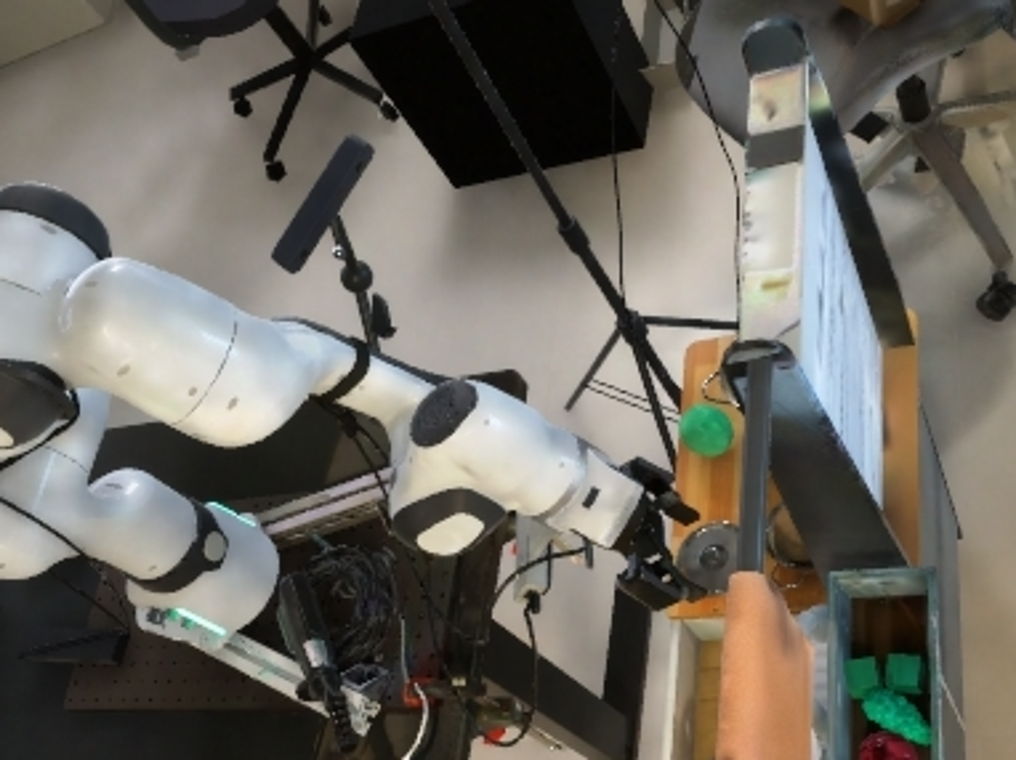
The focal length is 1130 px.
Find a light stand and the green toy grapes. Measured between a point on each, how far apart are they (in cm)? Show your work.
Light stand: at (581, 240), depth: about 164.9 cm
Green toy grapes: at (884, 713), depth: about 104.4 cm
Difference in the image plane: about 63.8 cm
Depth difference = 164.9 - 104.4 = 60.5 cm
Distance = sqrt(difference in the image plane^2 + depth difference^2) = sqrt(63.8^2 + 60.5^2) = 87.9 cm
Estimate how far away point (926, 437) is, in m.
1.53
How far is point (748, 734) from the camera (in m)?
0.74
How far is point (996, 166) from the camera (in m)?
2.11
